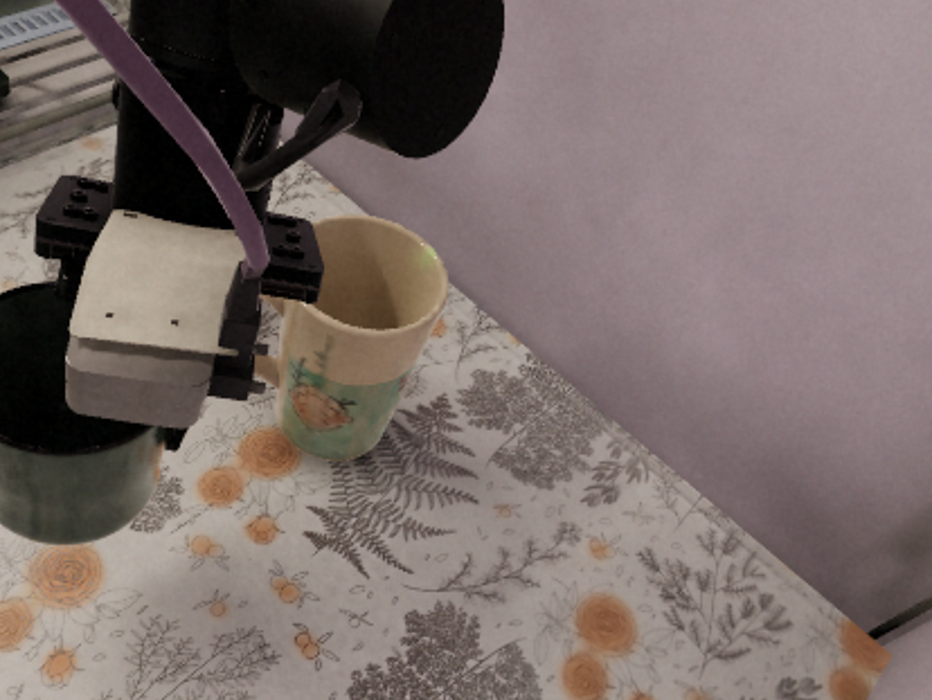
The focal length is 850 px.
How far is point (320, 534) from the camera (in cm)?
53.0
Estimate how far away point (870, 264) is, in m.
0.463
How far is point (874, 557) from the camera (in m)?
0.552
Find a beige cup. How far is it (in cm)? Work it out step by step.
Position in the image: (381, 304)
Edges: (285, 436), (392, 222)
Span in pixels = √((392 − 285)² + (436 − 222)²) = 239 px
Real span ≈ 15.1 cm
Distance from the camera = focal length × real span ÷ span in pixels = 850 × 15.1 ÷ 239 = 53.7 cm
